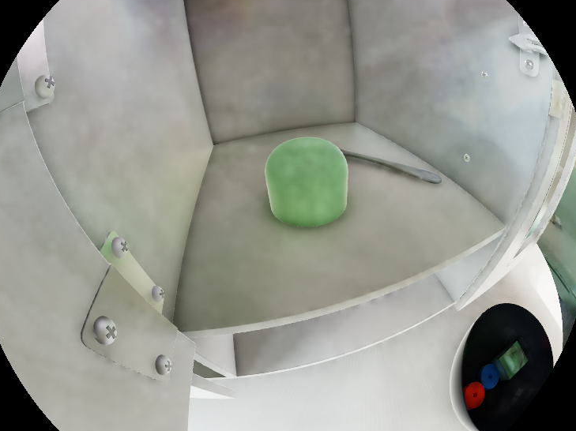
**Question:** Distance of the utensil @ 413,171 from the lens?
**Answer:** Roughly 173 mm

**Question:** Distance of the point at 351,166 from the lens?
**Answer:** Roughly 197 mm

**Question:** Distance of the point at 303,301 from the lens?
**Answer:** Roughly 95 mm

